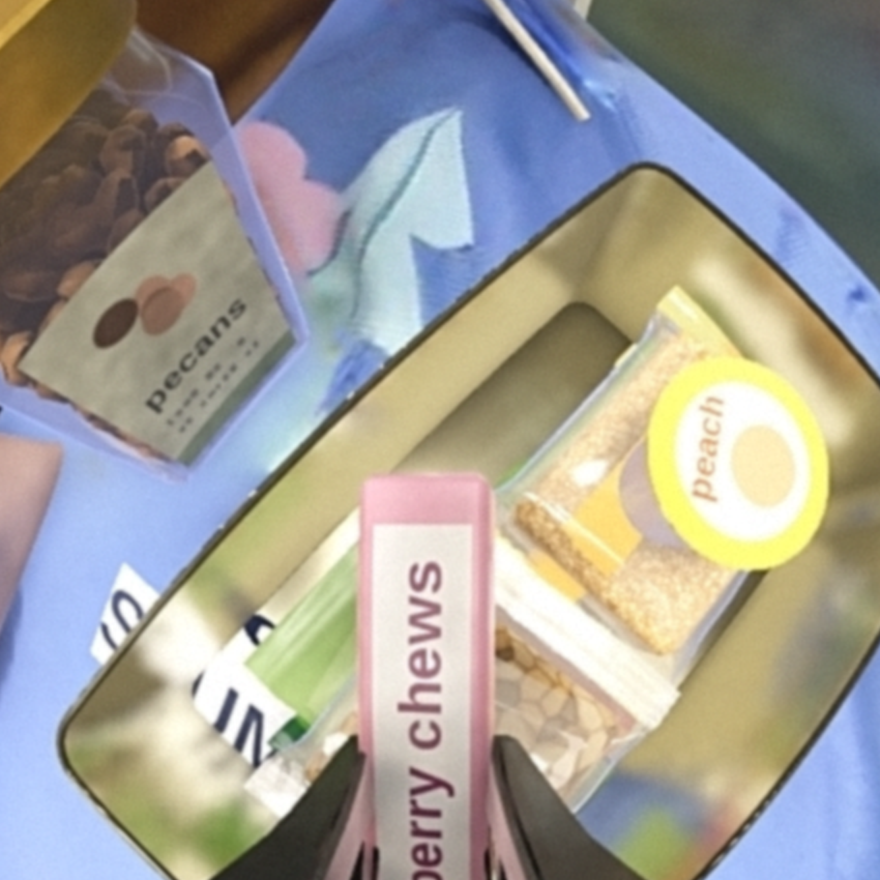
Input: fingers -> the jelly cup at (760, 442): lateral, vertical, depth, in centimeters? Just the number. Count right and up and forward as positive.
Output: [6.3, 5.2, 2.1]
Input: What would it take, sideways and vertically, for the arm to point at the white cord at (535, 54), in centimeters? Just the number. Positive means right and up.
Output: [4.6, 19.1]
Input: Along the approach axis only, how far from the fingertips to the white cord at (535, 54), in centimeters? Just the number.
Output: 18.7
